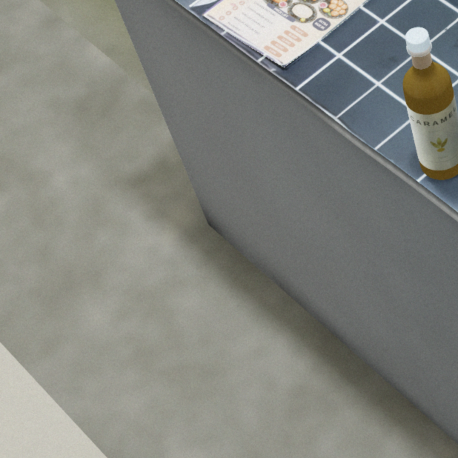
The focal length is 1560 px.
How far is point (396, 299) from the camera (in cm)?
293.9
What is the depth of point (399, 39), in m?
2.620
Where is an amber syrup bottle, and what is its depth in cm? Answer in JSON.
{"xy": [441, 104], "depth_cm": 228.4}
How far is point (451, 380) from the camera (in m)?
2.992
